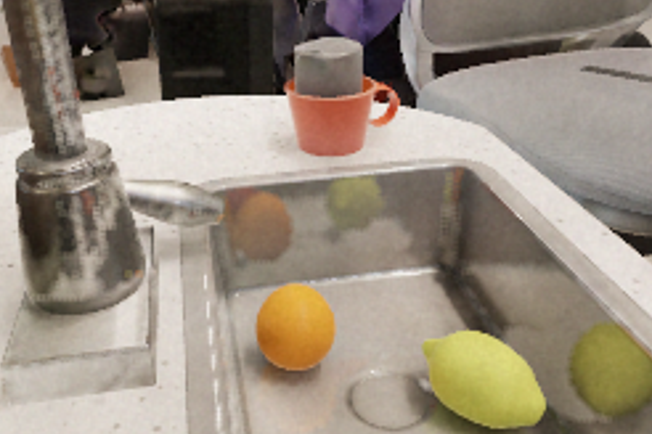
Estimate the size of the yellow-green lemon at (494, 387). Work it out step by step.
Actual size ≈ 6.0 cm
Edges: (425, 341), (540, 418)
Size in pixels = √((540 - 425)² + (418 - 341)²) = 138 px
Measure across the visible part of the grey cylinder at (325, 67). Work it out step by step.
Actual size ≈ 4.2 cm
Edges: (294, 67), (362, 67)
Size in pixels = 362 - 294 = 68 px
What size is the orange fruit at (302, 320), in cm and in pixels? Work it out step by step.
Actual size ≈ 4.1 cm
Edges: (266, 357), (324, 299)
Size in pixels = √((324 - 266)² + (357 - 299)²) = 82 px
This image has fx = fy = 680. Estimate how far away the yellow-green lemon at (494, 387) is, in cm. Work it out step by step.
Depth = focal length · actual size / size in pixels = 680 · 6.0 / 138 = 29.6 cm
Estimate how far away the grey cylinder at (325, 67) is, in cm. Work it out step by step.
Depth = focal length · actual size / size in pixels = 680 · 4.2 / 68 = 42.0 cm
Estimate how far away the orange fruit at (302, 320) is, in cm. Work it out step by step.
Depth = focal length · actual size / size in pixels = 680 · 4.1 / 82 = 34.0 cm
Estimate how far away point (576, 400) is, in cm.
30.0
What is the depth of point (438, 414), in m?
0.32
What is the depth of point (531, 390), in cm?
29.8
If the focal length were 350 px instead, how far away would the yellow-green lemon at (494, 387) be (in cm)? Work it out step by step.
Depth = focal length · actual size / size in pixels = 350 · 6.0 / 138 = 15.2 cm
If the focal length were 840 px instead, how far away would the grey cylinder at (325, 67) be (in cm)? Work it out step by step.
Depth = focal length · actual size / size in pixels = 840 · 4.2 / 68 = 51.9 cm
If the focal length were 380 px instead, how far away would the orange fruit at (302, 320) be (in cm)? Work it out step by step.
Depth = focal length · actual size / size in pixels = 380 · 4.1 / 82 = 19.0 cm
